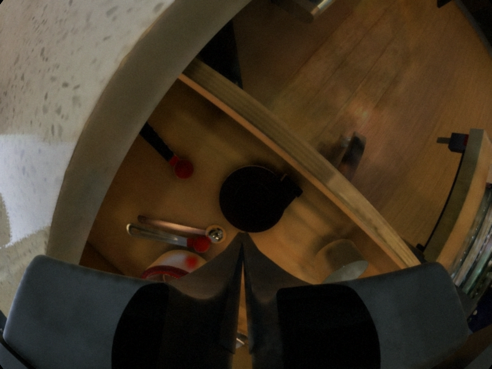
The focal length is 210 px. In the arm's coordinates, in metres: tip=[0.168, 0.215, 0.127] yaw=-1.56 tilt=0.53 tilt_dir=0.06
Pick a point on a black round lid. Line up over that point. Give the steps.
Black round lid: at (261, 198)
Going straight down, the gripper lands at: (245, 204)
Gap right in the picture ≈ 0.014 m
Gap up in the picture ≈ 0.006 m
Picture right, in the arm's axes = (cos(yaw), sin(yaw)) = (cos(-1.56), sin(-1.56)) = (0.011, -1.000)
Picture up, in the arm's axes = (-sin(yaw), cos(yaw)) = (1.000, 0.011)
Move = gap right * picture right + gap up * picture up = 0.014 * (0.011, -1.000) + 0.006 * (1.000, 0.011) = (0.006, -0.014) m
Target = tip + move = (0.168, 0.215) + (0.006, -0.014) = (0.174, 0.201) m
Distance to move = sqrt(0.006^2 + (-0.014)^2) = 0.015 m
Lined up before moving (within 0.02 m)? 0.015 < 0.02, so yes
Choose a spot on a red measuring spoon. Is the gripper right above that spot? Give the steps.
Red measuring spoon: at (202, 246)
Going straight down, the gripper lands at: (245, 204)
Gap right in the picture ≈ -0.044 m
Gap up in the picture ≈ -0.046 m
Picture right, in the arm's axes = (cos(yaw), sin(yaw)) = (cos(-1.56), sin(-1.56)) = (0.011, -1.000)
Picture up, in the arm's axes = (-sin(yaw), cos(yaw)) = (1.000, 0.011)
Move = gap right * picture right + gap up * picture up = -0.044 * (0.011, -1.000) + (-0.046) * (1.000, 0.011) = (-0.046, 0.043) m
Target = tip + move = (0.168, 0.215) + (-0.046, 0.043) = (0.122, 0.258) m
Distance to move = sqrt((-0.046)^2 + 0.043^2) = 0.063 m
Lined up (within 0.02 m)? 0.063 >= 0.02, so no
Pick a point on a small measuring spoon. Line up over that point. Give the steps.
Small measuring spoon: at (217, 234)
Going straight down, the gripper lands at: (245, 204)
Gap right in the picture ≈ -0.028 m
Gap up in the picture ≈ -0.033 m
Picture right, in the arm's axes = (cos(yaw), sin(yaw)) = (cos(-1.56), sin(-1.56)) = (0.011, -1.000)
Picture up, in the arm's axes = (-sin(yaw), cos(yaw)) = (1.000, 0.011)
Move = gap right * picture right + gap up * picture up = -0.028 * (0.011, -1.000) + (-0.033) * (1.000, 0.011) = (-0.033, 0.028) m
Target = tip + move = (0.168, 0.215) + (-0.033, 0.028) = (0.135, 0.243) m
Distance to move = sqrt((-0.033)^2 + 0.028^2) = 0.043 m
Lined up before moving (within 0.02 m)? 0.043 >= 0.02, so no
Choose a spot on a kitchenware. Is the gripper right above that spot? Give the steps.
Kitchenware: at (188, 264)
Going straight down, the gripper lands at: (245, 204)
Gap right in the picture ≈ -0.056 m
Gap up in the picture ≈ -0.056 m
Picture right, in the arm's axes = (cos(yaw), sin(yaw)) = (cos(-1.56), sin(-1.56)) = (0.011, -1.000)
Picture up, in the arm's axes = (-sin(yaw), cos(yaw)) = (1.000, 0.011)
Move = gap right * picture right + gap up * picture up = -0.056 * (0.011, -1.000) + (-0.056) * (1.000, 0.011) = (-0.057, 0.055) m
Target = tip + move = (0.168, 0.215) + (-0.057, 0.055) = (0.111, 0.270) m
Distance to move = sqrt((-0.057)^2 + 0.055^2) = 0.079 m
Lined up (within 0.02 m)? 0.079 >= 0.02, so no
